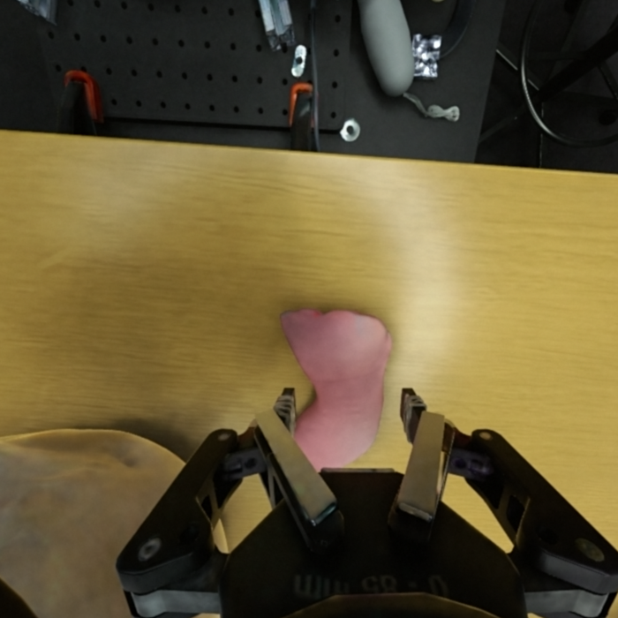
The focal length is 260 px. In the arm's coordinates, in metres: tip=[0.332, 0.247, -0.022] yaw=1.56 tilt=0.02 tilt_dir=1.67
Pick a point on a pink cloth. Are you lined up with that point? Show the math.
Pink cloth: at (352, 364)
Going straight down, the gripper lands at: (345, 383)
Gap right in the image ≈ 0.005 m
Gap up in the image ≈ 0.019 m
Image right, in the arm's axes = (cos(yaw), sin(yaw)) = (cos(1.56), sin(1.56)) = (0.011, 1.000)
Image up, in the arm's axes = (-sin(yaw), cos(yaw)) = (-1.000, 0.011)
Move = gap right × image right + gap up × image up = 0.005 × (0.011, 1.000) + 0.019 × (-1.000, 0.011) = (-0.019, 0.005) m
Goal = tip + move = (0.332, 0.247) + (-0.019, 0.005) = (0.313, 0.252) m
Distance to move = √((-0.019)² + 0.005²) = 0.01965 m
Lined up (within 0.02 m)? 0.01965 < 0.02, so yes
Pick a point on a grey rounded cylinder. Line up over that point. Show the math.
Grey rounded cylinder: at (389, 33)
Going straight down, the gripper lands at: (345, 383)
Gap right in the image ≈ 0.044 m
Gap up in the image ≈ 0.283 m
Image right, in the arm's axes = (cos(yaw), sin(yaw)) = (cos(1.56), sin(1.56)) = (0.011, 1.000)
Image up, in the arm's axes = (-sin(yaw), cos(yaw)) = (-1.000, 0.011)
Move = gap right × image right + gap up × image up = 0.044 × (0.011, 1.000) + 0.283 × (-1.000, 0.011) = (-0.283, 0.047) m
Goal = tip + move = (0.332, 0.247) + (-0.283, 0.047) = (0.049, 0.294) m
Distance to move = √((-0.283)² + 0.047²) = 0.287 m
Lined up already (within 0.02 m)? 0.287 ≥ 0.02, so no
